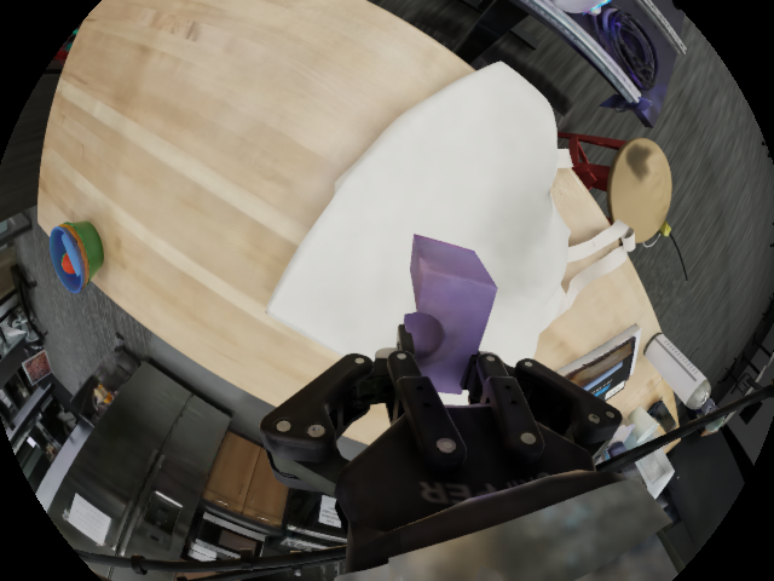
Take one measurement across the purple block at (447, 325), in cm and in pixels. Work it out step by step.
True size ≈ 7.8 cm
Endpoints: (440, 392), (457, 245)
Size in the image = sqrt((457 - 440)^2 + (392 - 245)^2) = 148 px
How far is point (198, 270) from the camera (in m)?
0.332
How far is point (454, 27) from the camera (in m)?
0.862
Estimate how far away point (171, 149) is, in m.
0.251
